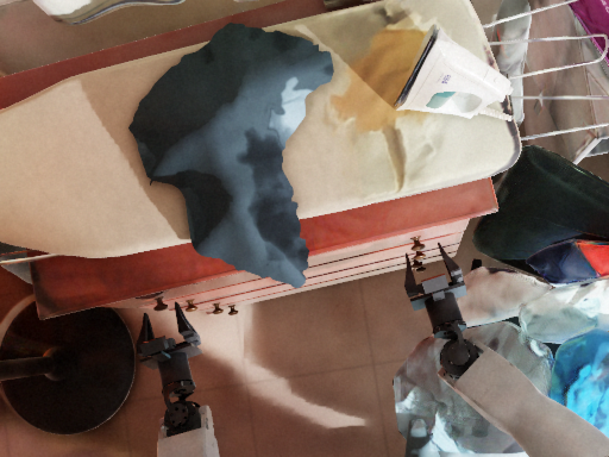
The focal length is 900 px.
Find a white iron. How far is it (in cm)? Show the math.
Position in the image: (438, 62)
Opposite edges: (410, 66), (504, 76)
Span in the image = sqrt((504 - 410)^2 + (76 - 66)^2) = 95 px
Physical span: about 13.0 cm
Distance from the camera = focal length * physical span / span in the image = 900 * 13.0 / 95 = 123.2 cm
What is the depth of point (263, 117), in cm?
135.7
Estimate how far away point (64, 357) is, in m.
2.48
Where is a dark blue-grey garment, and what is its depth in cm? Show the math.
Position in the image: (232, 187)
Opposite edges: (211, 256), (241, 24)
Span in the image = sqrt((241 - 211)^2 + (256 - 24)^2) = 234 px
Physical span: about 37.2 cm
Distance from the camera = focal length * physical span / span in the image = 900 * 37.2 / 234 = 143.1 cm
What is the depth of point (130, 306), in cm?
177.0
